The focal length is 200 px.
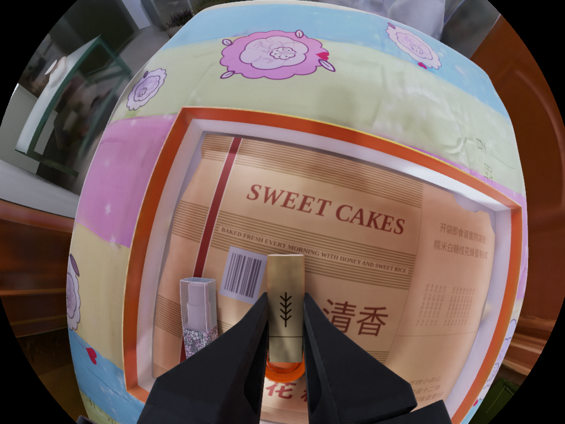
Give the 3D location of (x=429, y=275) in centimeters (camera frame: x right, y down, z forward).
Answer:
(11.1, 4.8, 12.0)

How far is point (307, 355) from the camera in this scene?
0.254 feet

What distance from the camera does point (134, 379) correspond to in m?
0.092

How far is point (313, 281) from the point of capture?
124mm

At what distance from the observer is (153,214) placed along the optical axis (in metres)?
0.117

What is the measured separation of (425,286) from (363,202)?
8.1 centimetres

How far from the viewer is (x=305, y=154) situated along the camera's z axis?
0.461 ft

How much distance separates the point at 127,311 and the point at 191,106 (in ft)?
0.482

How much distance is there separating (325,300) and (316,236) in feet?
0.142

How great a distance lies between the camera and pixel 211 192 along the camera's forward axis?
0.139 m

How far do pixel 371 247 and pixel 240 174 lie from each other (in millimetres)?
104

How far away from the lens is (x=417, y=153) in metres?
0.105

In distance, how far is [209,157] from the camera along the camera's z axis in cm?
14.4

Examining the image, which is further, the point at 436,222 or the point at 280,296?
the point at 436,222

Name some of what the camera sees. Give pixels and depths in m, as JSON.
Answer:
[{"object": "gold lipstick", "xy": [289, 327], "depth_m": 0.090}]

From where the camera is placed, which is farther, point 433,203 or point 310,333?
point 433,203

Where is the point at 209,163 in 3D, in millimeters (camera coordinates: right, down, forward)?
(-54, -36, 143)

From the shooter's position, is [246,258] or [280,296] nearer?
[280,296]
